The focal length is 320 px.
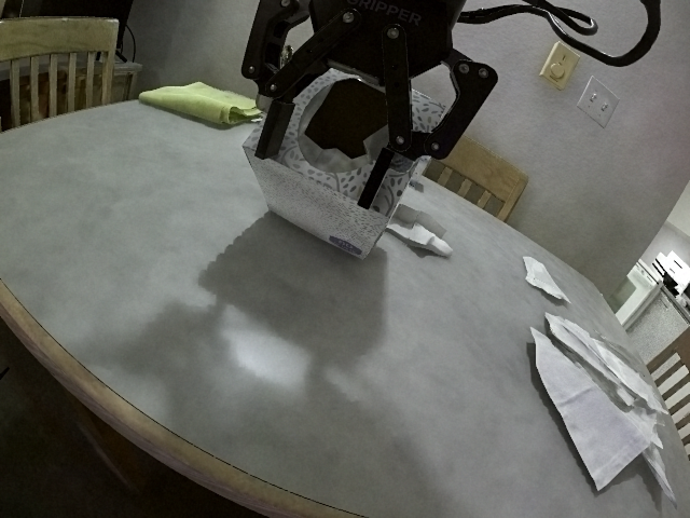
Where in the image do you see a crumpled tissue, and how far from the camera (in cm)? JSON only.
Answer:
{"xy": [549, 287], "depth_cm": 49.1}

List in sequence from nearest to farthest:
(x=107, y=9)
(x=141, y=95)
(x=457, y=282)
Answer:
(x=457, y=282)
(x=141, y=95)
(x=107, y=9)

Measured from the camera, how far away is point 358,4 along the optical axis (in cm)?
13.2

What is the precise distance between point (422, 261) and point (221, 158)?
11.42 inches

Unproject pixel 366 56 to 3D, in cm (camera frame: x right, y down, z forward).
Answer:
(1.1, -10.6, 14.5)

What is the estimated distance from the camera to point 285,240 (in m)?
0.297

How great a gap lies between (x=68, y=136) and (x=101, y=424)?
37.0 cm

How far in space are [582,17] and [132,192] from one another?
1.295 feet

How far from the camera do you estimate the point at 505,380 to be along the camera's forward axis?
258mm

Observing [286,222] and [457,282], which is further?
[457,282]

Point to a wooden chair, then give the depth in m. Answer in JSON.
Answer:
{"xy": [682, 350], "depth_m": 0.569}

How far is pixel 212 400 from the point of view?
0.490ft

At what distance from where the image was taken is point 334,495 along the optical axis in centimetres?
13.2

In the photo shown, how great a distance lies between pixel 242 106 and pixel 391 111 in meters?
0.523

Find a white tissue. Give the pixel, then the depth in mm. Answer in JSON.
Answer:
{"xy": [602, 414], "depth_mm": 231}

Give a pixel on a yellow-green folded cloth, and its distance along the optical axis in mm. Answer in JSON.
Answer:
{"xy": [222, 108], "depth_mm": 460}

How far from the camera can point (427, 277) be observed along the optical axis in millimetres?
351

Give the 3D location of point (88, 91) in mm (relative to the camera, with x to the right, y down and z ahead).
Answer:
(-727, -476, 613)

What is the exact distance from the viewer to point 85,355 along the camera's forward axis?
0.129 meters

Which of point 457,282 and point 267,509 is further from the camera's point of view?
point 457,282

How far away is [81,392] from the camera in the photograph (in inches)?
4.62
